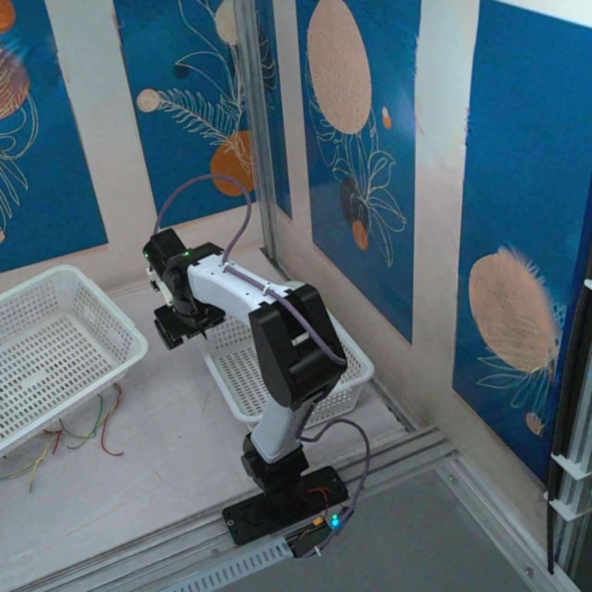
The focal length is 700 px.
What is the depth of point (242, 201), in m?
1.728
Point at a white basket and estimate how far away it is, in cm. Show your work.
Pixel: (70, 274)
Edge pixels: (3, 292), (78, 406)
Size in the image = √((78 − 3)² + (406 − 292)²) = 136 px
Physical size ≈ 25.4 cm
Distance from the camera = focal length × physical size / size in the image = 700 × 25.4 / 136 = 130.7 cm
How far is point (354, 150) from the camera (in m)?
1.230
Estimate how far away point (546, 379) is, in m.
0.902
